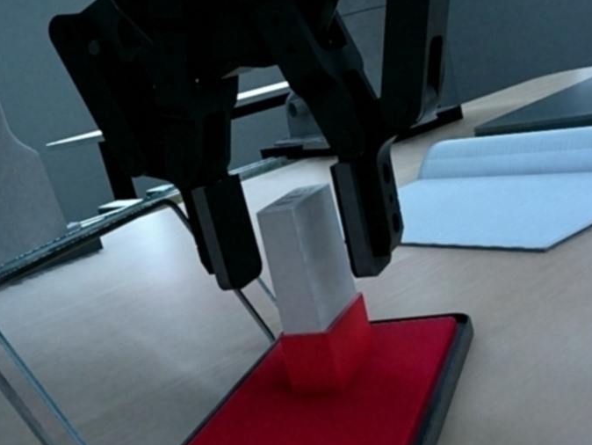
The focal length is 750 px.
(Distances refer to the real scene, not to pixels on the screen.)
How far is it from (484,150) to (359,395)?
0.366 meters

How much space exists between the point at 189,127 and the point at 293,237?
0.049 meters

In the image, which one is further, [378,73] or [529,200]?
[378,73]

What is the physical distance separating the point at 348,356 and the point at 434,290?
10.5 cm

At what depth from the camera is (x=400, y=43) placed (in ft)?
0.687

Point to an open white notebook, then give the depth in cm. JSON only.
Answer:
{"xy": [465, 179], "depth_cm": 56.5}

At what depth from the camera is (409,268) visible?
1.280 feet

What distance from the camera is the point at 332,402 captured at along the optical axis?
9.45 inches

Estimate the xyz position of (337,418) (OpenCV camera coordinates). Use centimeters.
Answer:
(1.3, 6.0, 22.9)

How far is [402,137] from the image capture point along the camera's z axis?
2.883 ft

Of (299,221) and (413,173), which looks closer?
(299,221)

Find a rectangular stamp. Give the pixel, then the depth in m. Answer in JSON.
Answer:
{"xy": [328, 353], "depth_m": 0.244}

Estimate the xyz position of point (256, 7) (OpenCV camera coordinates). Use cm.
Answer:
(-1.1, -6.1, 21.8)

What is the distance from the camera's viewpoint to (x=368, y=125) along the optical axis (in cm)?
22.5

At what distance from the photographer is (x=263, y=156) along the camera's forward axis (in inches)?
39.35

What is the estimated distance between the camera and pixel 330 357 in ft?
0.801

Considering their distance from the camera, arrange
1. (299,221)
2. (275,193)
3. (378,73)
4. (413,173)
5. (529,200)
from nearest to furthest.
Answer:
(299,221) < (529,200) < (413,173) < (275,193) < (378,73)

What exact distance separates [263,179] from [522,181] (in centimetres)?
39.0

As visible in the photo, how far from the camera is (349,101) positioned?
221 mm
